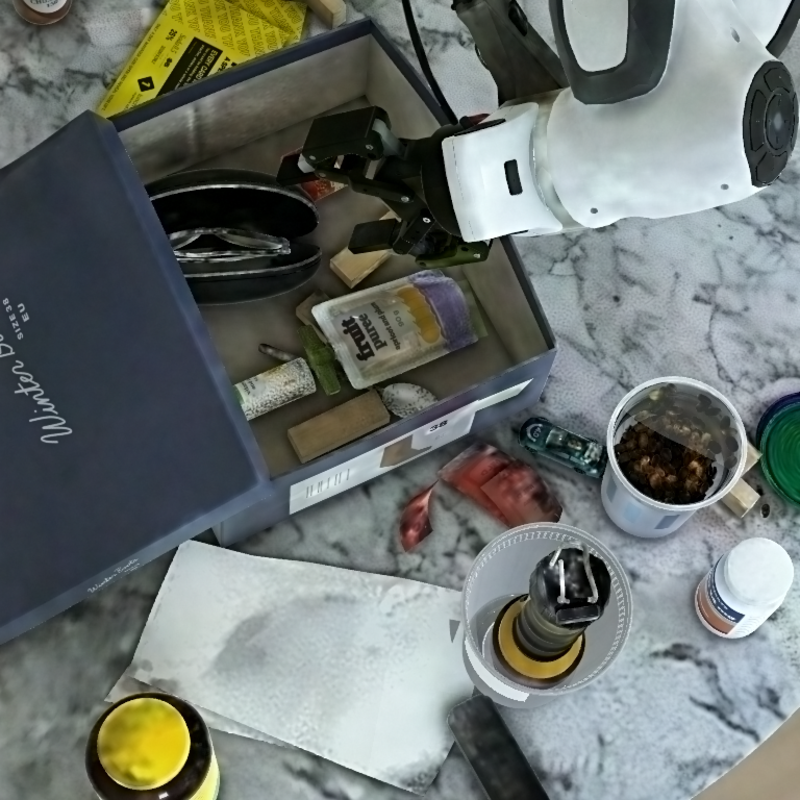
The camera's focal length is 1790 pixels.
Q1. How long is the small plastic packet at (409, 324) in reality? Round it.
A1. 11 centimeters.

